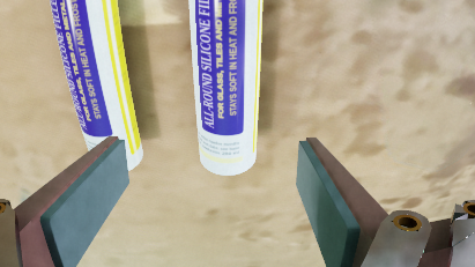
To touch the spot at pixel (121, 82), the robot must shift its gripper 73mm to the left, 14mm up and 99mm forward.
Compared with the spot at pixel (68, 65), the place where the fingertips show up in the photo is lower.
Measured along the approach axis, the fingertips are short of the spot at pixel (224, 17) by 66mm.
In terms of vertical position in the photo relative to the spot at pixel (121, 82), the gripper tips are further down.
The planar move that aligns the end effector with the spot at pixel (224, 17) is 4mm to the right and 58mm up.
